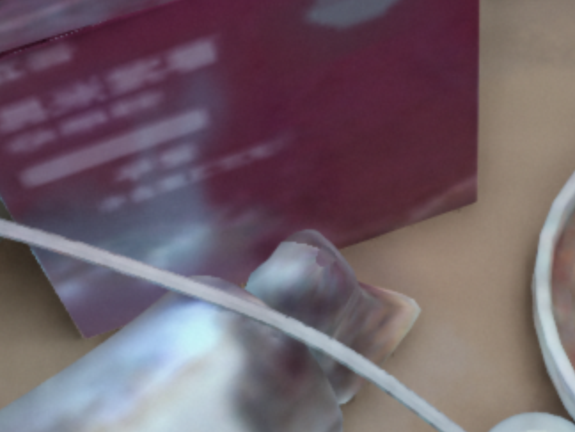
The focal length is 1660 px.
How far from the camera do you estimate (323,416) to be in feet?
1.191

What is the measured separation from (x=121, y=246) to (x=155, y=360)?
3.4 cm

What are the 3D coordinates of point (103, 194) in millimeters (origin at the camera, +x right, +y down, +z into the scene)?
(-38, -4, 342)

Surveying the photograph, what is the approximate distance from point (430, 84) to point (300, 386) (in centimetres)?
6.9

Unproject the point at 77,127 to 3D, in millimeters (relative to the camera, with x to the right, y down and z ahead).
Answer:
(-40, -17, 315)

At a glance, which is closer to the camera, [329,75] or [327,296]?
[329,75]

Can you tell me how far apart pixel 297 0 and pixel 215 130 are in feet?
0.139

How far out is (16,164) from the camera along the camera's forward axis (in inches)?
12.59

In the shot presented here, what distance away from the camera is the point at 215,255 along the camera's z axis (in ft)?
1.261

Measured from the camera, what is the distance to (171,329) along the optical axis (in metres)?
0.344

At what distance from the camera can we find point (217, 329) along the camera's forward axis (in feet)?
1.122

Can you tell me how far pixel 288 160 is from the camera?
0.356 metres

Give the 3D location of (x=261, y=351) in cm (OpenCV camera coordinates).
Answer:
(-0.5, 2.8, 34.4)

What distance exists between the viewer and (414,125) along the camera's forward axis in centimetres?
36.0

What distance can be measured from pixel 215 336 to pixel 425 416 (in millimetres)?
46

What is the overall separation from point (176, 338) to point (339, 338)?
0.049m

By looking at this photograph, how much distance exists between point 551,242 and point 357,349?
0.050 meters

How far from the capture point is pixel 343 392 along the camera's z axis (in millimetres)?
384

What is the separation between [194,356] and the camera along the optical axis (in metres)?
0.341
